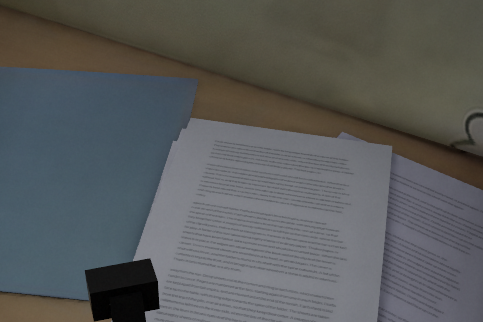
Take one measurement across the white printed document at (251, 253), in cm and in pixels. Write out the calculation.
True size ~ 21.0 cm
Edges: (142, 238), (381, 272)
Size in pixels = sqrt((381 - 142)**2 + (272 - 238)**2) = 241 px
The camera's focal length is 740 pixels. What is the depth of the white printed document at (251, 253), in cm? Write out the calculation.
Depth = focal length * true size / size in pixels = 740 * 21.0 / 241 = 64.5 cm
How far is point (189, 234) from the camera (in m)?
0.662
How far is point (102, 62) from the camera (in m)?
0.869
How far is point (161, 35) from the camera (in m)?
0.861
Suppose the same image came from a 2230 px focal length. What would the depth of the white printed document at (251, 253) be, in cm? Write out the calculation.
Depth = focal length * true size / size in pixels = 2230 * 21.0 / 241 = 194.3 cm
